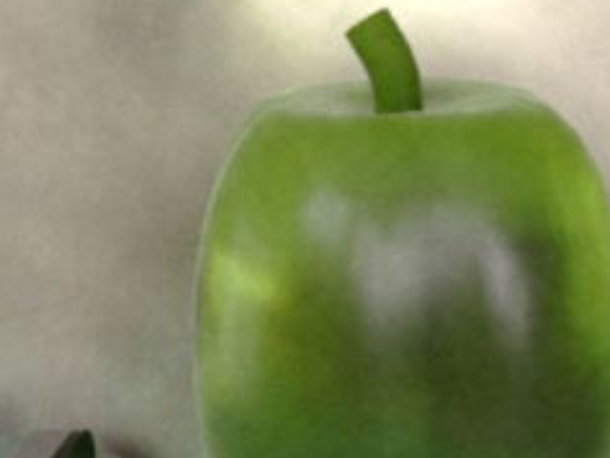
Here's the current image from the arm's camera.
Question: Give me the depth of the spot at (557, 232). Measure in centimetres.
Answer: Around 16.9 centimetres.

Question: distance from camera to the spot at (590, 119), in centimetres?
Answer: About 23.5 centimetres.

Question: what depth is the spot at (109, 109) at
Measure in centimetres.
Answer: Around 24.0 centimetres.

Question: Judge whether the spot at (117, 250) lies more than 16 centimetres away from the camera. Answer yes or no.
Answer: yes

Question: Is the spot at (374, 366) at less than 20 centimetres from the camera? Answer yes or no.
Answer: yes

